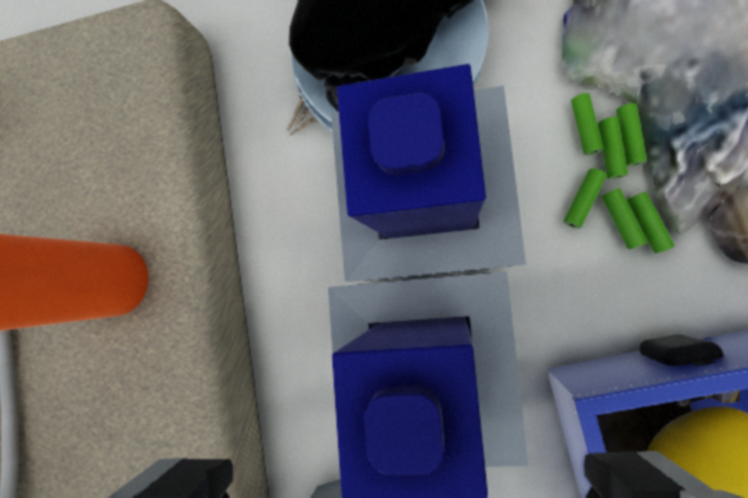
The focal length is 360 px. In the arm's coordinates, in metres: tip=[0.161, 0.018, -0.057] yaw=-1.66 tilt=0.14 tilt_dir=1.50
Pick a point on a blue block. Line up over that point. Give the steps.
Blue block: pixel (399, 161)
Spot straight below the gripper: (419, 433)
Error right in the picture ≈ -0.003 m
Error up in the picture ≈ 0.083 m
Picture right, in the arm's axes = (cos(yaw), sin(yaw)) = (cos(-1.66), sin(-1.66)) = (-0.089, -0.996)
Picture up, in the arm's axes = (-sin(yaw), cos(yaw)) = (0.996, -0.089)
Move = error right × picture right + error up × picture up = -0.003 × (-0.089, -0.996) + 0.083 × (0.996, -0.089) = (0.083, -0.004) m
Goal = tip + move = (0.161, 0.018) + (0.083, -0.004) = (0.244, 0.014) m
Distance to move = √(0.083² + (-0.004)²) = 0.083 m
Lined up to begin with (within 0.02 m)? 0.083 ≥ 0.02, so no
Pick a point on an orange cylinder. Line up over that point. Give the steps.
Orange cylinder: pixel (36, 274)
Spot straight below the gripper: (419, 433)
Error right in the picture ≈ -0.189 m
Error up in the picture ≈ 0.051 m
Picture right, in the arm's axes = (cos(yaw), sin(yaw)) = (cos(-1.66), sin(-1.66)) = (-0.089, -0.996)
Picture up, in the arm's axes = (-sin(yaw), cos(yaw)) = (0.996, -0.089)
Move = error right × picture right + error up × picture up = -0.189 × (-0.089, -0.996) + 0.051 × (0.996, -0.089) = (0.068, 0.184) m
Goal = tip + move = (0.161, 0.018) + (0.068, 0.184) = (0.229, 0.202) m
Distance to move = √(0.068² + 0.184²) = 0.196 m
Lined up to begin with (within 0.02 m)? 0.196 ≥ 0.02, so no
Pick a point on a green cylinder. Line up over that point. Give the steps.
Green cylinder: pixel (621, 206)
Spot straight below the gripper: (419, 433)
Error right in the picture ≈ 0.122 m
Error up in the picture ≈ 0.088 m
Picture right, in the arm's axes = (cos(yaw), sin(yaw)) = (cos(-1.66), sin(-1.66)) = (-0.089, -0.996)
Picture up, in the arm's axes = (-sin(yaw), cos(yaw)) = (0.996, -0.089)
Move = error right × picture right + error up × picture up = 0.122 × (-0.089, -0.996) + 0.088 × (0.996, -0.089) = (0.077, -0.129) m
Goal = tip + move = (0.161, 0.018) + (0.077, -0.129) = (0.238, -0.111) m
Distance to move = √(0.077² + (-0.129)²) = 0.150 m
Lined up to begin with (within 0.02 m)? 0.150 ≥ 0.02, so no
